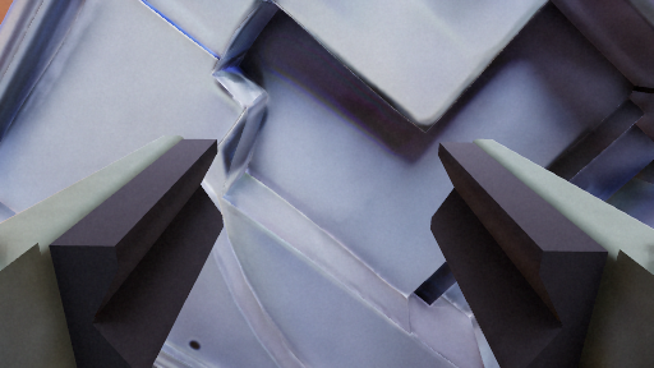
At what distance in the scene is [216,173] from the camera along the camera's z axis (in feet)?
0.593

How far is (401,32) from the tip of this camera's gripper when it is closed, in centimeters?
8.8

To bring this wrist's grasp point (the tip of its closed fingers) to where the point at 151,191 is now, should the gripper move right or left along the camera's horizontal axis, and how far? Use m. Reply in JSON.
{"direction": "left", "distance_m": 0.027}

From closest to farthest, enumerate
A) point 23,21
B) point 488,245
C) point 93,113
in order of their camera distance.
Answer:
point 488,245, point 23,21, point 93,113

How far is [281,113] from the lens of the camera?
0.199 meters

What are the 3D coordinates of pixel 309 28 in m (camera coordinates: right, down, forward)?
(-0.007, -0.059, 0.167)

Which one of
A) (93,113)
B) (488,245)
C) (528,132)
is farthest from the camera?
(528,132)

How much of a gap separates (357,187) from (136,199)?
15.2 centimetres

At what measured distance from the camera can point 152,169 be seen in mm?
76

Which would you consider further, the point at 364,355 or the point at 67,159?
the point at 364,355

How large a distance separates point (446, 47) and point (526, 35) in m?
0.042

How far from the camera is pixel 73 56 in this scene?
165 millimetres

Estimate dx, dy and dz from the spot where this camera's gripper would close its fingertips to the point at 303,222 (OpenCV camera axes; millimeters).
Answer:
(-12, 19, 107)

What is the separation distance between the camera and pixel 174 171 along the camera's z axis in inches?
2.94

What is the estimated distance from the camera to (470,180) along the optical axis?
0.075 metres

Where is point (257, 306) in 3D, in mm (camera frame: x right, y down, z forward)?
(-32, 56, 199)

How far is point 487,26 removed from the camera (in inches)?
6.33

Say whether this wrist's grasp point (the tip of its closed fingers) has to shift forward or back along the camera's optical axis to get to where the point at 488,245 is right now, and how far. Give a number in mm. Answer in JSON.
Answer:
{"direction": "back", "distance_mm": 26}

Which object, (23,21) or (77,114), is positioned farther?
(77,114)

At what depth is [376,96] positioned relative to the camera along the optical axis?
0.193 meters

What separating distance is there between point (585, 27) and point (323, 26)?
0.103 meters

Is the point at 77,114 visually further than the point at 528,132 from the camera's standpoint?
No

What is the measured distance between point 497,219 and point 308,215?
156 millimetres

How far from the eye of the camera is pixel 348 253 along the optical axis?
21.7 cm

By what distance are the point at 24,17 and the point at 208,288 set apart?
118mm

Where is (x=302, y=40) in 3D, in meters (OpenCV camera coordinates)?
(-0.011, -0.062, 0.188)

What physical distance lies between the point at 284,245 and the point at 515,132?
0.114 m
